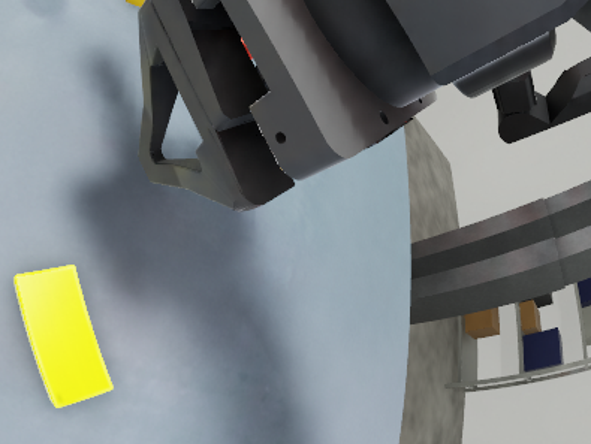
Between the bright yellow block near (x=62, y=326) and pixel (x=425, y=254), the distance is 60 cm.
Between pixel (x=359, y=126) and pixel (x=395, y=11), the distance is 3 cm.
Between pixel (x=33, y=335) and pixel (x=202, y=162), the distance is 11 cm.
